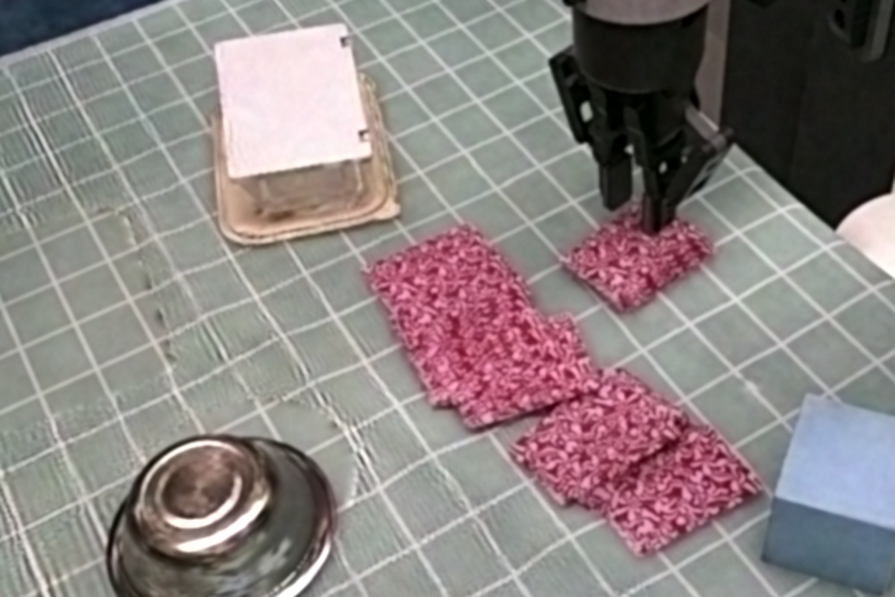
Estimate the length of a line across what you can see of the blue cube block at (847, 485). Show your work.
Real size ≈ 9.6 cm
Opposite edges: (823, 580), (867, 410)
Size in the image = √((867 − 823)² + (580 − 410)²) = 176 px
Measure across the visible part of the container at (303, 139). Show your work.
Real size ≈ 9.8 cm
Opposite edges: (224, 130), (363, 109)
Size in the image = √((363 − 224)² + (130 − 109)²) = 141 px
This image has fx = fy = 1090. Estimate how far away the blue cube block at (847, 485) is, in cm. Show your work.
Distance = focal length × real size ÷ size in the image = 1090 × 9.6 ÷ 176 = 59.5 cm
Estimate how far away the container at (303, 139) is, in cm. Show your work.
Distance = focal length × real size ÷ size in the image = 1090 × 9.8 ÷ 141 = 75.8 cm
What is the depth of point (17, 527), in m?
0.654
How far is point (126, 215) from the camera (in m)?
0.810
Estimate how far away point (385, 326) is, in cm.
73.5
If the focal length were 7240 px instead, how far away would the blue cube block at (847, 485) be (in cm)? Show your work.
Distance = focal length × real size ÷ size in the image = 7240 × 9.6 ÷ 176 = 394.9 cm
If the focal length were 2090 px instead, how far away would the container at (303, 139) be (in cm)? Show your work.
Distance = focal length × real size ÷ size in the image = 2090 × 9.8 ÷ 141 = 145.3 cm
